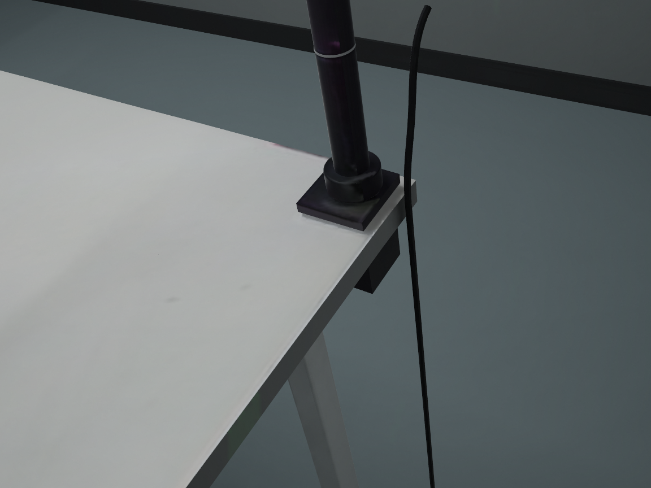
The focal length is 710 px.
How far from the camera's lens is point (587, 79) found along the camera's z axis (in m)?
1.878

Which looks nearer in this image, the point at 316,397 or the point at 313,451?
the point at 316,397

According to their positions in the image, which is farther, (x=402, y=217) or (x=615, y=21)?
(x=615, y=21)

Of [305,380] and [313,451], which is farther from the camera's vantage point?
[313,451]

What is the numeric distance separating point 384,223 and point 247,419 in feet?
0.679

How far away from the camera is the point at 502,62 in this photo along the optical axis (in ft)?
6.517

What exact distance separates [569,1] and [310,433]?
1.359 metres

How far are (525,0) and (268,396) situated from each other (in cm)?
161.3

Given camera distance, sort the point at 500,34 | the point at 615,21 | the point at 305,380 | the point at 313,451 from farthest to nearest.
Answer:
1. the point at 500,34
2. the point at 615,21
3. the point at 313,451
4. the point at 305,380

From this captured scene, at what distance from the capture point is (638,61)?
1.781 meters

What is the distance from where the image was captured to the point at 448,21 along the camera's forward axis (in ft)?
6.567

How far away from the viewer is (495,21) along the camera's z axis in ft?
6.306

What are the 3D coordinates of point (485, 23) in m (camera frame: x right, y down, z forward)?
(0.436, -0.603, 1.943)

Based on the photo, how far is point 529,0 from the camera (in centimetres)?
183.1

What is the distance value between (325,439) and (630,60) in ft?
4.489

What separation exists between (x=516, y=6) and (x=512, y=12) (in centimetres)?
2.0

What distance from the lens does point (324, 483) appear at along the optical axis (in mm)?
1018

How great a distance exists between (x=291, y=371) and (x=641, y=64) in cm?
158.7

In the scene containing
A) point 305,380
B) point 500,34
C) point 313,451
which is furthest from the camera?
point 500,34

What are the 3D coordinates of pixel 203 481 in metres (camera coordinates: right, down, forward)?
(-0.081, 0.157, 0.470)

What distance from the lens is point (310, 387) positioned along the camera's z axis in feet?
2.724

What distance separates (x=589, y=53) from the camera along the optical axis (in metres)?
1.838

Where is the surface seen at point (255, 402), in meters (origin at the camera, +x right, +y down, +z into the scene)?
(-0.050, 0.112, 0.501)
